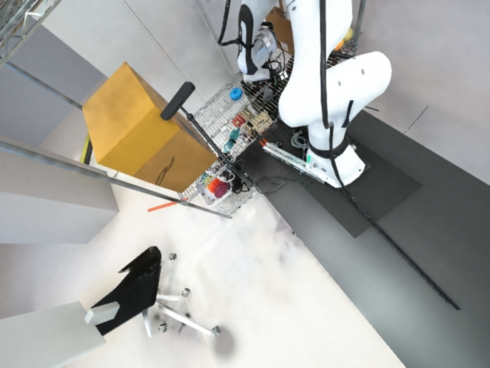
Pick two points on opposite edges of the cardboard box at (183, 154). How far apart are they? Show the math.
Real size ≈ 37.6 cm
Edge pixels: (162, 186), (198, 133)
Size in the image = √((198 − 162)² + (186 − 133)²) = 64 px
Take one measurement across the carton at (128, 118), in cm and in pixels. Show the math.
Real size ≈ 36.1 cm
Edge pixels: (94, 152), (155, 92)
Size in the image = √((155 − 94)² + (152 − 92)²) = 86 px
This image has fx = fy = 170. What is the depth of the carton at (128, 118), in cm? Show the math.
Depth = focal length × real size / size in the image = 170 × 36.1 / 86 = 71.4 cm
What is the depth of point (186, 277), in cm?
165.3
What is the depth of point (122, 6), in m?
1.136
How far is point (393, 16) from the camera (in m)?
0.807
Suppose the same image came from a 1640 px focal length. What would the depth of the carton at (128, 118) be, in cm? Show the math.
Depth = focal length × real size / size in the image = 1640 × 36.1 / 86 = 688.4 cm
